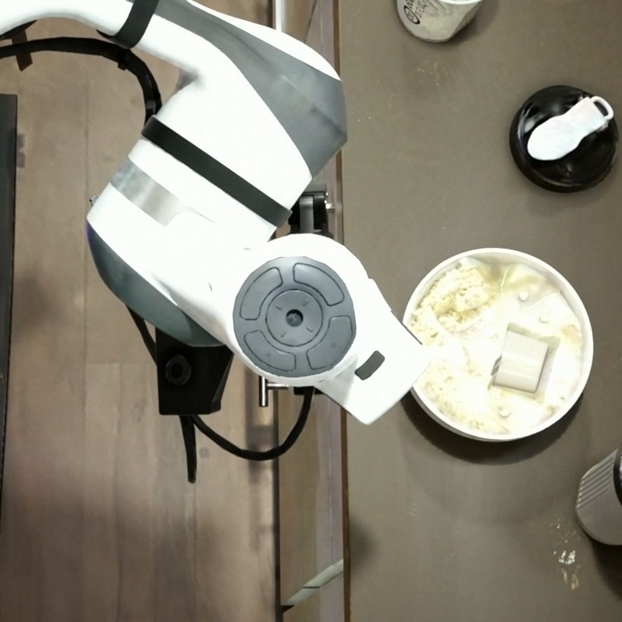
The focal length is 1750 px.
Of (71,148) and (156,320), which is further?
(71,148)

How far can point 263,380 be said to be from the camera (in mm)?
2169

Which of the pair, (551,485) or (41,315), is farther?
(41,315)

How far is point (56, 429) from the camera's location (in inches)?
95.11

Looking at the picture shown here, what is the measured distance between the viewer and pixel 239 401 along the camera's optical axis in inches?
96.47

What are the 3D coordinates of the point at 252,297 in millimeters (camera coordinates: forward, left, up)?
(960, 32, 7)

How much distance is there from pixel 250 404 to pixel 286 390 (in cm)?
25.8

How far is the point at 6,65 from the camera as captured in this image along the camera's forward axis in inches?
99.47

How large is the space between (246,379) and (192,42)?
1.505 meters

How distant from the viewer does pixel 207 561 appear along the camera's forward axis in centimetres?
239.6

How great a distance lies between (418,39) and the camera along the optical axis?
1.597 meters

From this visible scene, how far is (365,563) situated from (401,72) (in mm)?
444

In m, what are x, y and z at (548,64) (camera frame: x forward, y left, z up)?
(1.604, -0.218, 0.226)

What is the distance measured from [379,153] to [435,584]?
1.259ft

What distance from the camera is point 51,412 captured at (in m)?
2.420

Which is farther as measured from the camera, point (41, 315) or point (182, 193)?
point (41, 315)

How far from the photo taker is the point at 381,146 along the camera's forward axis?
5.150 ft
